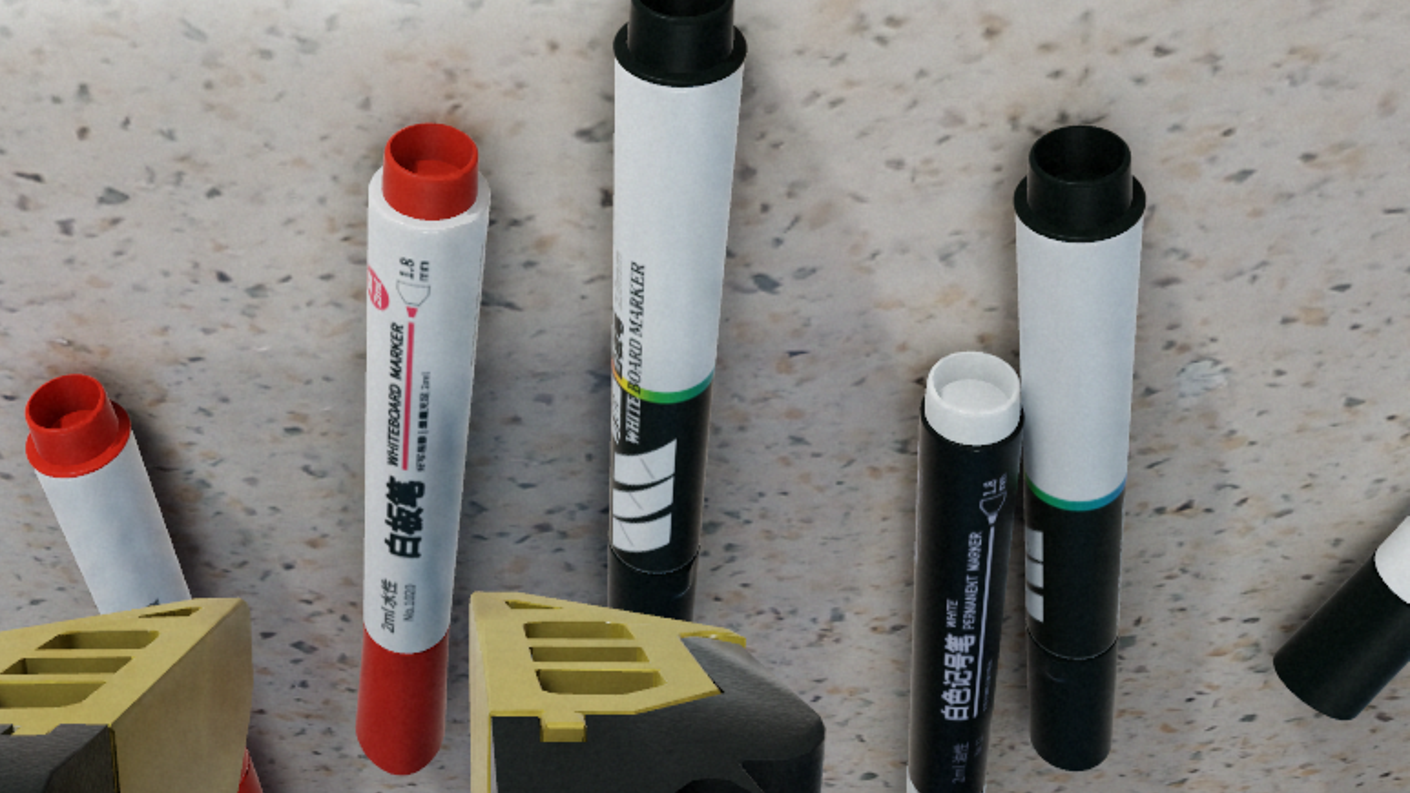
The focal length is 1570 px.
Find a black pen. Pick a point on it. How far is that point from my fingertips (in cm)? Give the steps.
Where the fingertips would meet: at (362, 626), depth ≈ 18.4 cm
Black pen: at (947, 666), depth ≈ 27.3 cm
Forward = object depth - fingertip depth = 27.3 - 18.4 = 8.9 cm
Right of the fingertips ≈ 9.6 cm
Down from the fingertips ≈ 2.9 cm
Total distance = sqrt(forward^2 + right^2 + down^2) = sqrt(8.9^2 + 9.6^2 + 2.9^2) = 13.4 cm
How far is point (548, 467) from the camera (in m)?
0.264
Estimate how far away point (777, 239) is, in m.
0.230
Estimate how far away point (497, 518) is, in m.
0.274
